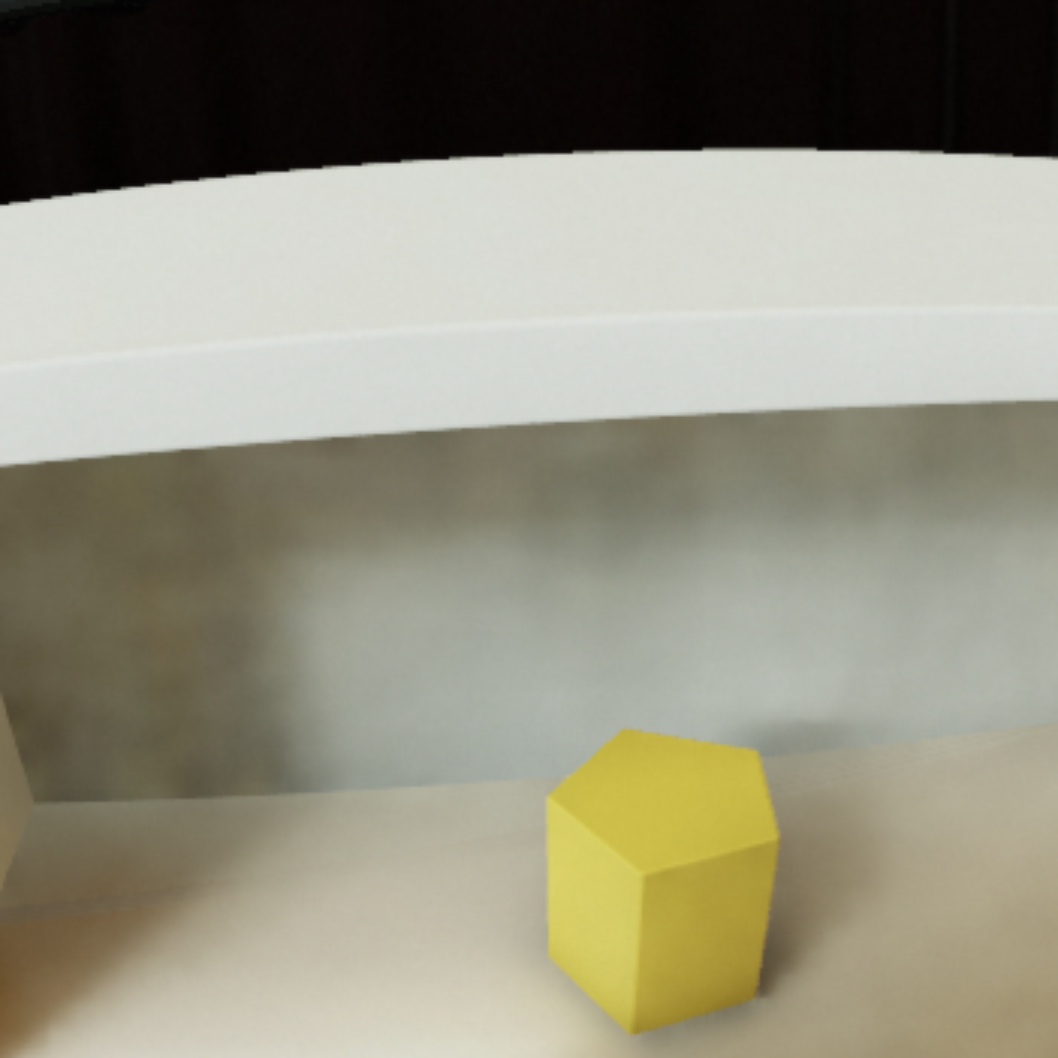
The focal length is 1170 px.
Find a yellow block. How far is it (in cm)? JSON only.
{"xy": [709, 848], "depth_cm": 18.0}
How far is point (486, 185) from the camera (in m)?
0.184
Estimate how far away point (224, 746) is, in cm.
25.6
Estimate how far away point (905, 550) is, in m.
0.244
